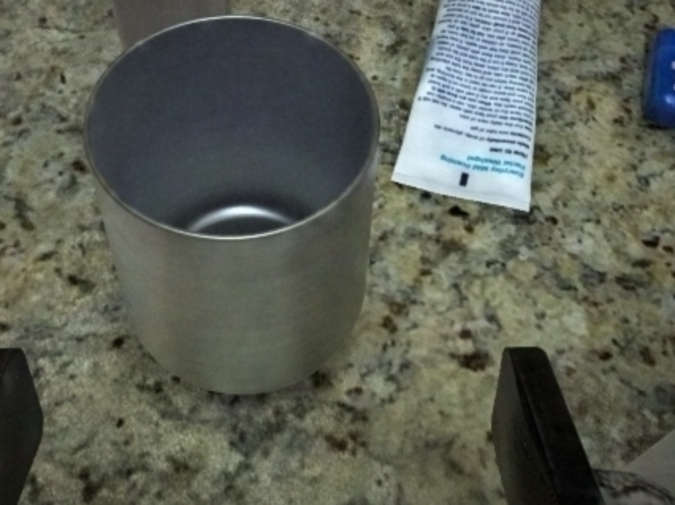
Along where the gripper points, the separation between its tips and the metal cup seen at column 271, row 170 is 141 mm.
Measured sideways from the fingers, the position of the point at column 187, row 440 is 34 mm left.
Projected onto the approach axis, the distance from the fingertips to the point at column 466, row 307 comes to 123 mm.
